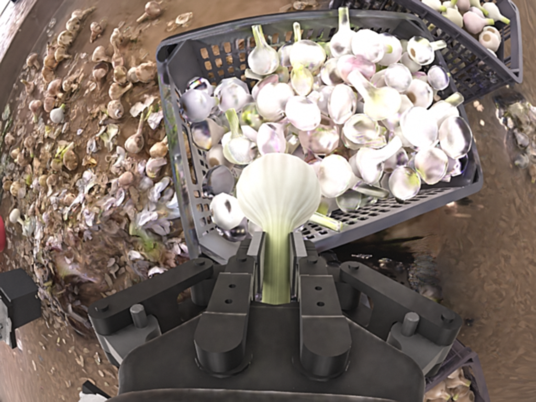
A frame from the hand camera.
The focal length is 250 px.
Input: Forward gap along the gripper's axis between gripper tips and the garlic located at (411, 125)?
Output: About 13.4 centimeters along the axis.
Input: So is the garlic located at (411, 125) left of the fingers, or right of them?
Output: Right, as far as I can tell.
